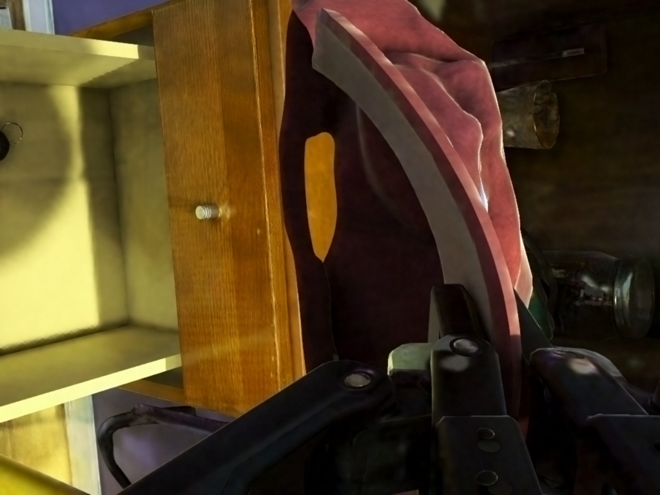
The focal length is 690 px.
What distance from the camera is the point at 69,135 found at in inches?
29.54

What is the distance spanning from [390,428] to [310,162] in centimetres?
44.6

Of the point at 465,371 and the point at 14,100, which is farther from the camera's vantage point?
the point at 14,100

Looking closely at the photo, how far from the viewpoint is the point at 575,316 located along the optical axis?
2.249ft

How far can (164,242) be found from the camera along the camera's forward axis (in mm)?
753

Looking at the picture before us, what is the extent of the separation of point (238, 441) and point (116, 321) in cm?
74.1

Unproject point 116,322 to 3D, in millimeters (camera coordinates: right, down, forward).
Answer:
(-249, 88, 800)

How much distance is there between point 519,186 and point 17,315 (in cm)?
57.5

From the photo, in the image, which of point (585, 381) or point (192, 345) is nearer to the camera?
point (585, 381)

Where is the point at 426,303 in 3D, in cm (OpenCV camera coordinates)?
(4.9, 2.9, 35.2)

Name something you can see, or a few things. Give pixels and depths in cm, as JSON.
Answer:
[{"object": "drawer", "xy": [238, 244], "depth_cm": 55.3}]

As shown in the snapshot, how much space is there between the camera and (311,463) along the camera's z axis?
0.12m

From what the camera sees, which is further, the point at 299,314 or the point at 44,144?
the point at 44,144

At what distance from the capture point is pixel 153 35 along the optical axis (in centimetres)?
58.9

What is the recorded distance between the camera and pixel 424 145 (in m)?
0.14

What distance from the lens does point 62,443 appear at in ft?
5.16

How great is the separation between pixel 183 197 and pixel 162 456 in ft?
3.07

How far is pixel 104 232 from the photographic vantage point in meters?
0.79
